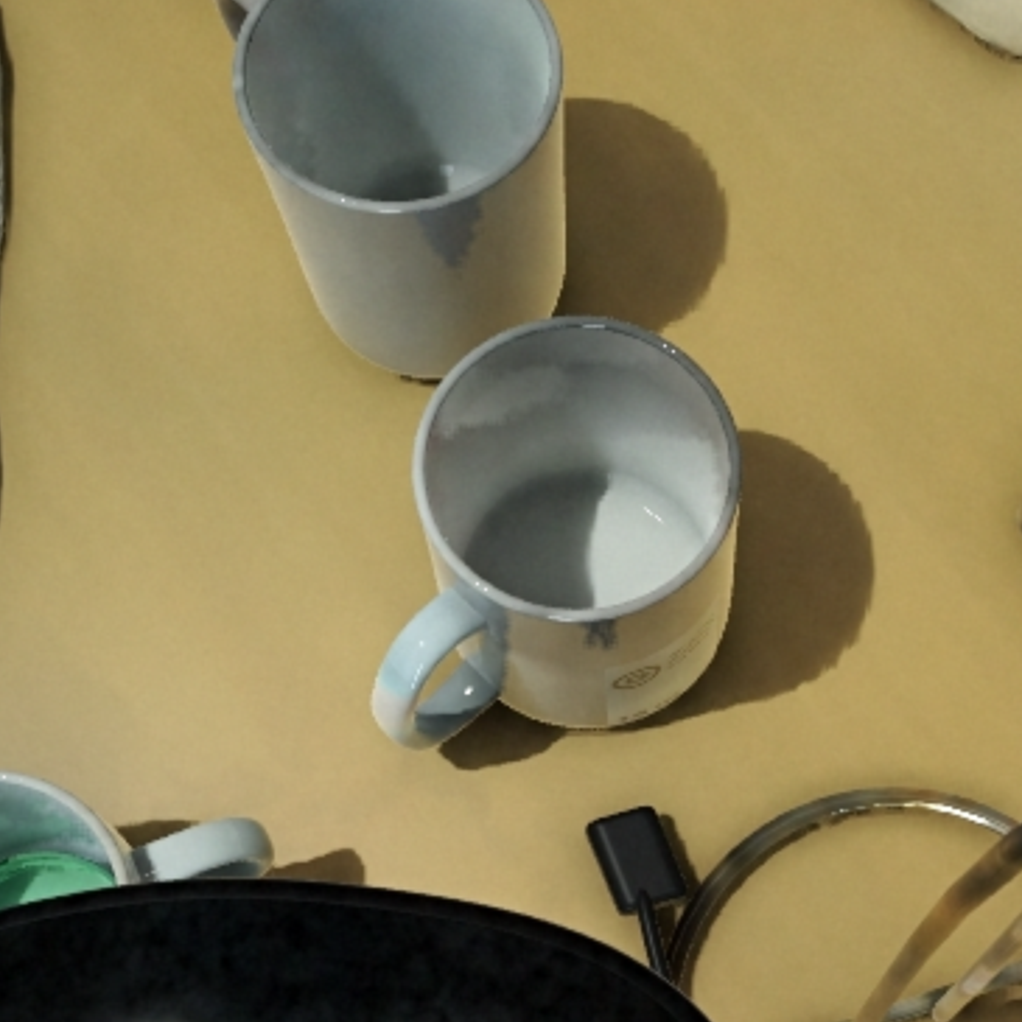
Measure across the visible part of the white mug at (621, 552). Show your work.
Real span ≈ 8.7 cm
Edge pixels: (420, 519), (733, 571)
Span in the image = √((733 - 420)² + (571 - 519)²) = 317 px
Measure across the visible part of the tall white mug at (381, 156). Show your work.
Real span ≈ 8.1 cm
Edge pixels: (266, 180), (562, 120)
Span in the image = √((562 - 266)² + (180 - 120)²) = 302 px
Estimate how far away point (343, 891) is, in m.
0.275
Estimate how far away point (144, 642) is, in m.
0.616
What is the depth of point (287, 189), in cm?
54.3
